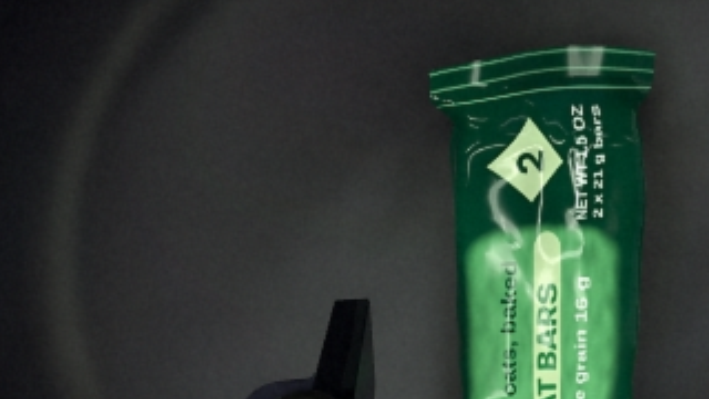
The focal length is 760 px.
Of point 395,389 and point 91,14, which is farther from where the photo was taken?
point 395,389

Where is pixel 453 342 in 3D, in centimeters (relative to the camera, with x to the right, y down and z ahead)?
(2.5, 3.7, 19.4)

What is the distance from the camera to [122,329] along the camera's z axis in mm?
200

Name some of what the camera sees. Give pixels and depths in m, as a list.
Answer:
- green snack packet (557, 123): 0.155 m

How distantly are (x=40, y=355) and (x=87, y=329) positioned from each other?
0.01 metres

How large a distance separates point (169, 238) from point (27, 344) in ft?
0.15

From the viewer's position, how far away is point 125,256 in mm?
194

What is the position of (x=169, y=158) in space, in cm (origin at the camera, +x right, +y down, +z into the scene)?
(-4.4, -1.0, 18.6)

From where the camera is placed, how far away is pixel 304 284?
193 millimetres

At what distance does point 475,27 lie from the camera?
17.2cm

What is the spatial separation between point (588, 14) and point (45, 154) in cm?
12.9

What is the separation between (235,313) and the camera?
196 millimetres

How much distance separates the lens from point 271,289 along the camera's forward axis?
194 mm

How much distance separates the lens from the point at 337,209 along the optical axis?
0.19 meters

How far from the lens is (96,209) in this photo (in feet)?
0.63
